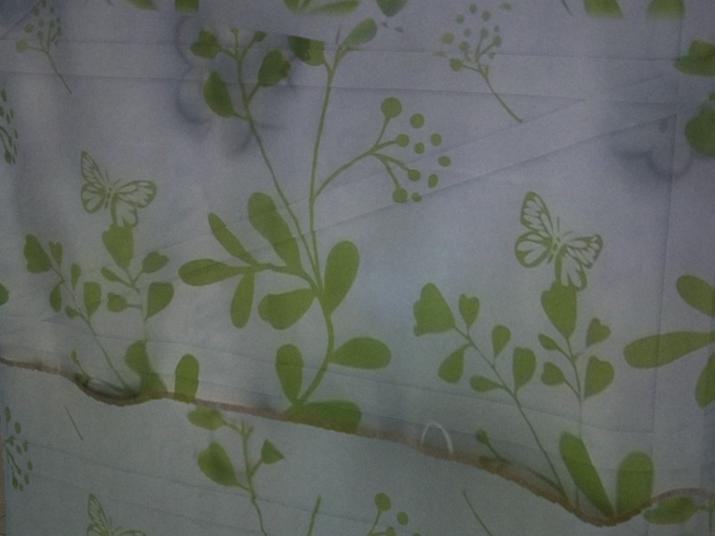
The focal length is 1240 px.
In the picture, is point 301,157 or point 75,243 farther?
point 75,243

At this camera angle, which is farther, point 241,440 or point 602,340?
point 241,440

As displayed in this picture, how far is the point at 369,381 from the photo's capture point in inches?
56.37

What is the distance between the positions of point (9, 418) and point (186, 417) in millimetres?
318

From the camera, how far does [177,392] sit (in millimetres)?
1582

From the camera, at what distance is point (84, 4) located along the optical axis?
60.43 inches

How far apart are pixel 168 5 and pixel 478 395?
23.65 inches

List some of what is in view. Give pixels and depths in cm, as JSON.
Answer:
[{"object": "curtain", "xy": [681, 167], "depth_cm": 121.1}]

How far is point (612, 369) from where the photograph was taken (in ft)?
4.126

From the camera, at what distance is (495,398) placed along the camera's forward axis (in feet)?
4.452

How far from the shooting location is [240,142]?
145.5 centimetres

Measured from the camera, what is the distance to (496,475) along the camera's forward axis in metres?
1.364

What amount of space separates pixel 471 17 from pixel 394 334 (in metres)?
0.362

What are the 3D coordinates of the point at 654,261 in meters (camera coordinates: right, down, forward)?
(0.293, -0.007, 1.229)

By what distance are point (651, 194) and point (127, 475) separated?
0.789 metres

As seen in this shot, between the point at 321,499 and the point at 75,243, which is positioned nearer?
the point at 321,499

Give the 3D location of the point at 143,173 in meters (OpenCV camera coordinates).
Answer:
(-0.267, -0.118, 1.552)

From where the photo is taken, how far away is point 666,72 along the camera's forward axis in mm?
1191
